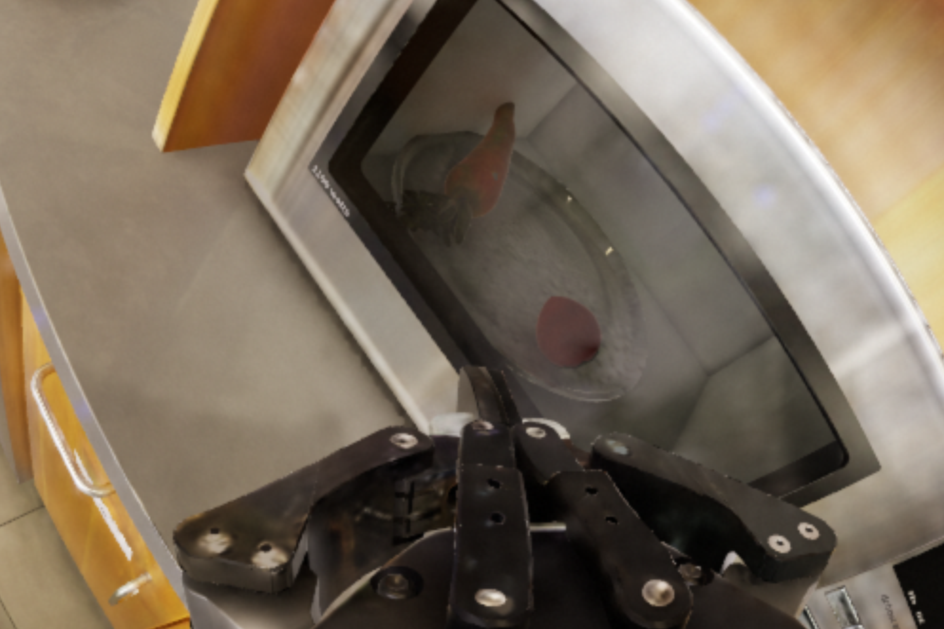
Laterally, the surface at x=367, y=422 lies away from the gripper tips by 4.2 centimeters left.
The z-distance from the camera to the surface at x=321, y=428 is 33.0 centimeters.
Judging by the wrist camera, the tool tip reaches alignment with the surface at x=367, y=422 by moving down.
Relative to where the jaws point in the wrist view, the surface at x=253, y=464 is 8.5 centimeters down.
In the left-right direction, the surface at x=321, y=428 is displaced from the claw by 6.7 centimeters left.
